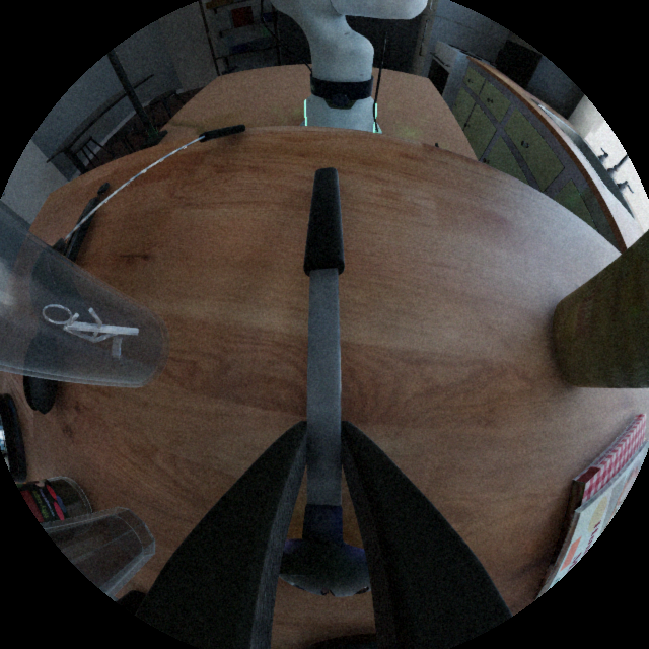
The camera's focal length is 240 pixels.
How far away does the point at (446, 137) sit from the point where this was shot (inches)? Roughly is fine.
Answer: approximately 17 in
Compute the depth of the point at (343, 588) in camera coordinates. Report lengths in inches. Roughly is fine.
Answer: approximately 2 in
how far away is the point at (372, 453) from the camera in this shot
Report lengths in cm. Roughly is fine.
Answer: approximately 6 cm
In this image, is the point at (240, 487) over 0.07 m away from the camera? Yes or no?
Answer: no
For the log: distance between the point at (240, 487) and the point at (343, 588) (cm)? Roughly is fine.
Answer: approximately 8 cm
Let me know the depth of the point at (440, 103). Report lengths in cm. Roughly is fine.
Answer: approximately 48 cm
